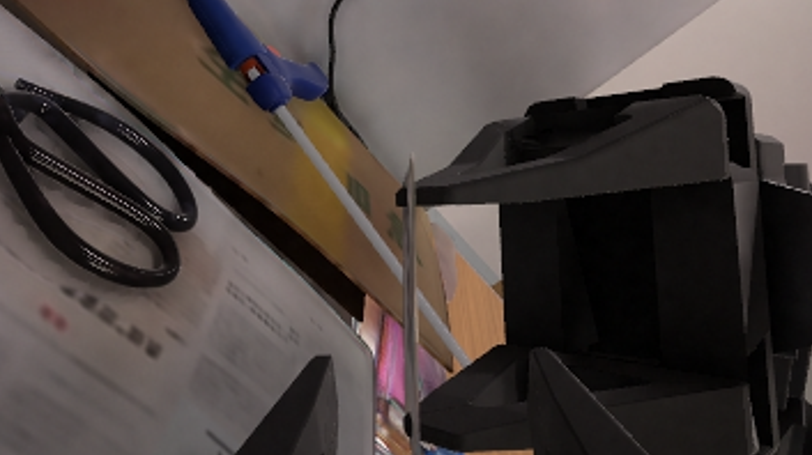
How far does the TCP still need to travel forward to reach the level of the blue hot glue gun at x=277, y=79 in inches?
About 12.4 inches
Is the thin white rod at x=385, y=256 less than 20 inches from where the fingers end?
Yes
How much farther forward along the gripper's pointing direction is the black scissors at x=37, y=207 than the fingertips in inches?
About 4.5 inches
The blue hot glue gun at x=277, y=79, left of the hand or right of it?
Left
how far the black power cord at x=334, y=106 from gripper fingers
I need it in inches.
About 16.7 inches
Say whether the arm needs to shift left or right to align with the black scissors.
Left
